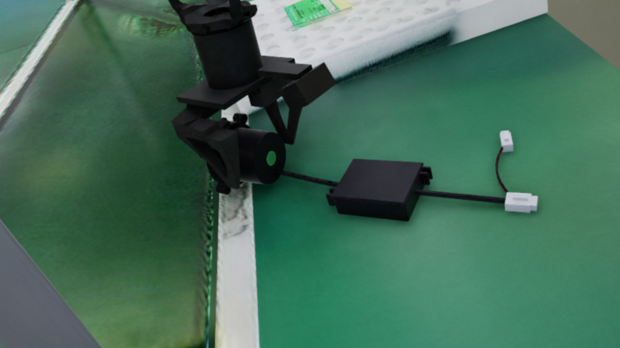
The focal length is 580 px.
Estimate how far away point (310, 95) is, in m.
0.498
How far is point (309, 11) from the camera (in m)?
0.870
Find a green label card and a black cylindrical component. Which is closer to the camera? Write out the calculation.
Green label card: at (320, 3), depth ~ 88.3 cm
Black cylindrical component: at (265, 161), depth ~ 59.6 cm
Comparison: 59.6 < 88.3
Answer: black cylindrical component
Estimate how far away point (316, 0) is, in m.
0.898
